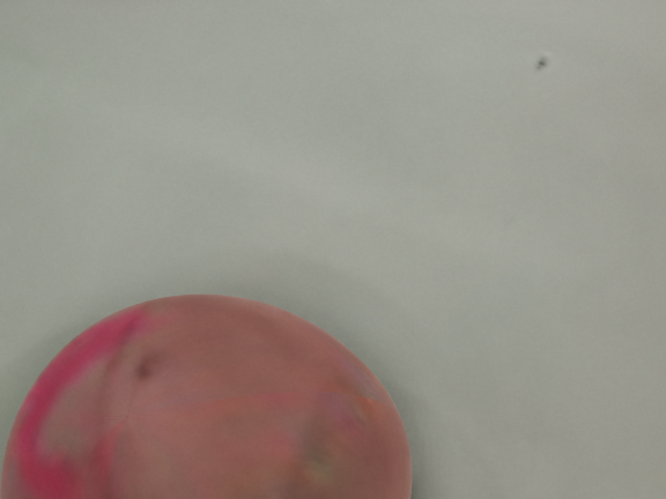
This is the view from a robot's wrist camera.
Of the point at (300,32) and the point at (26,424), which one is farther from the camera? -> The point at (300,32).
Based on this photo, what's the distance between the point at (528,441) and the point at (316,25)? Roughly is fine. -> 11 cm.
Is the point at (528,441) more distant from the camera than 13 cm? -> Yes.
What is the Euclidean distance between the point at (300,32) and the point at (504,42)? Roughly is fine. -> 5 cm.
In this picture, how far from the camera is the point at (504,42)? Roughly is fine. -> 25 cm.
In this picture, how far from the camera is the point at (544,362)? Roughly is fine. -> 22 cm.
